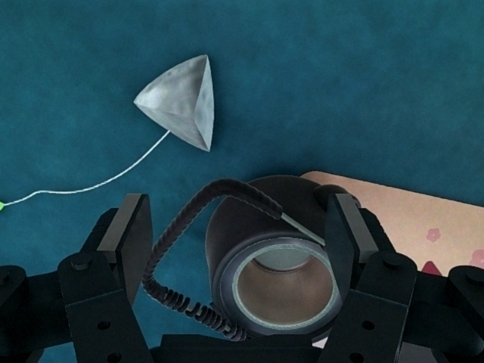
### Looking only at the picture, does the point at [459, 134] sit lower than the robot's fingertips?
No.

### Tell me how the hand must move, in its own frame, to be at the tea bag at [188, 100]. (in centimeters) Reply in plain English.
Along the gripper's own axes, the tea bag at [188, 100] is offset from the fingertips by 2.7 cm left, 1.7 cm up and 9.5 cm forward.

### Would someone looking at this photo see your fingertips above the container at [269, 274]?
Yes.

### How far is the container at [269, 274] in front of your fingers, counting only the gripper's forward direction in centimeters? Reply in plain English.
The container at [269, 274] lies ahead of the gripper tips, along the gripper axis, by 10.5 cm.

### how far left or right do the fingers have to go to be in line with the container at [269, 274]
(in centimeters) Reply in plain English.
The side-to-side move that centers the gripper on the container at [269, 274] is 1.9 cm right.

